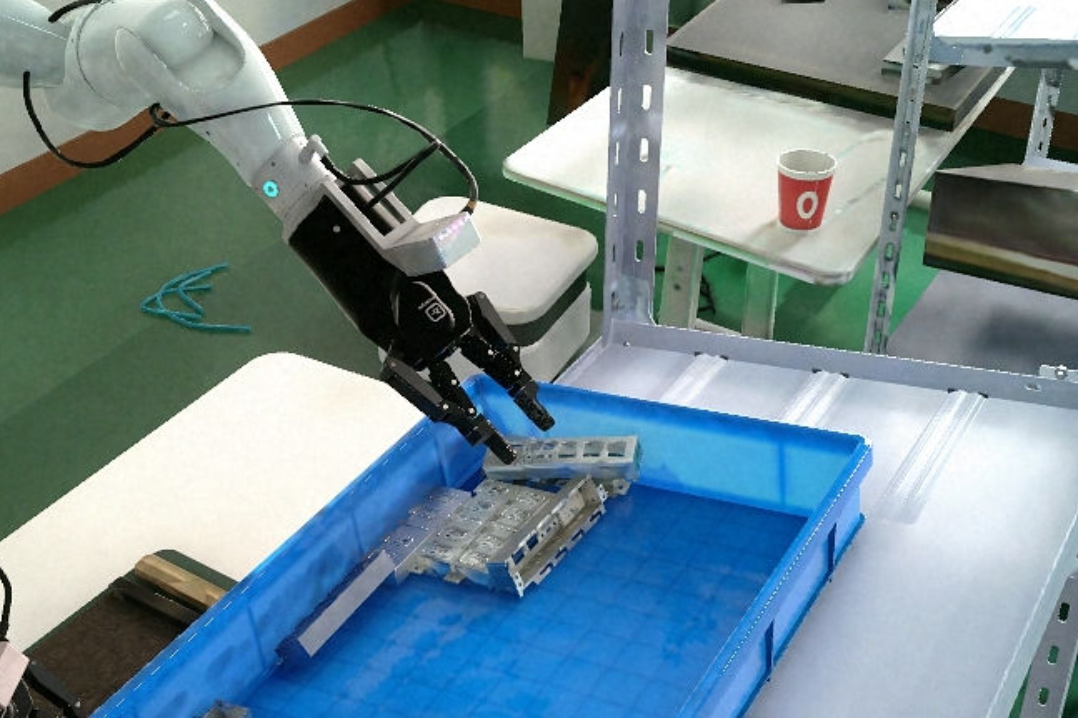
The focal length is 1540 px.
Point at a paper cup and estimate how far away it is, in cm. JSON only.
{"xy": [815, 177], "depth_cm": 238.7}
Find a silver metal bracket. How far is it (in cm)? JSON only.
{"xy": [344, 597], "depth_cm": 111.1}
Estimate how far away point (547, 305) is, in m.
3.000
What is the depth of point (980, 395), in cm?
130.1
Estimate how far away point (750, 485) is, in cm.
119.5
